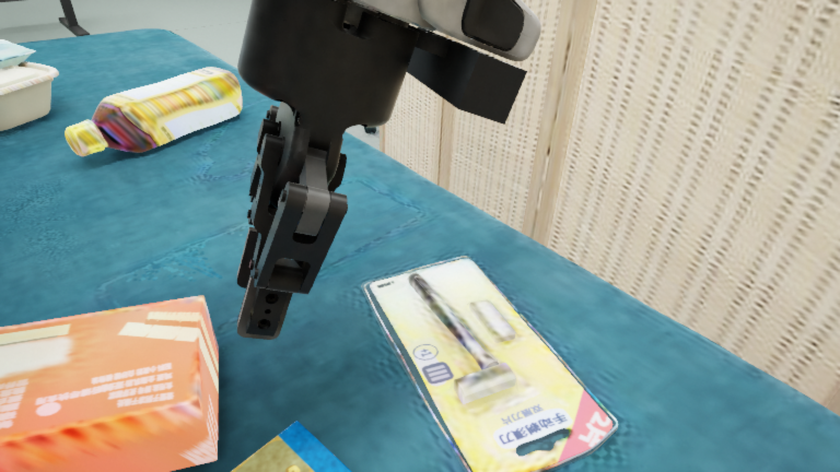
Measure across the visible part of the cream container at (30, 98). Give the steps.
Physical span: about 4.4 cm
Edges: (21, 88), (31, 120)
Span in the image = sqrt((31 - 21)^2 + (120 - 88)^2) = 34 px
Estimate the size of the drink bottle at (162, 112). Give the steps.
Physical span: about 17.9 cm
Edges: (100, 131), (240, 90)
Span in the image = sqrt((240 - 100)^2 + (131 - 90)^2) = 146 px
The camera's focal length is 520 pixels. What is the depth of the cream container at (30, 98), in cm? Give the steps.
Depth = focal length * physical span / span in the image = 520 * 4.4 / 34 = 67.3 cm
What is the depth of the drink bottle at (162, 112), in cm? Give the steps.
Depth = focal length * physical span / span in the image = 520 * 17.9 / 146 = 63.8 cm
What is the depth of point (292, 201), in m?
0.203
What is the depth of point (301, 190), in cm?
20.5
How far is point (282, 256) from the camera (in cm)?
22.2
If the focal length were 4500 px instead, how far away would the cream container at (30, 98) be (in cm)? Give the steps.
Depth = focal length * physical span / span in the image = 4500 * 4.4 / 34 = 582.4 cm
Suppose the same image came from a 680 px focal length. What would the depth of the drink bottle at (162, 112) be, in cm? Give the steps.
Depth = focal length * physical span / span in the image = 680 * 17.9 / 146 = 83.4 cm
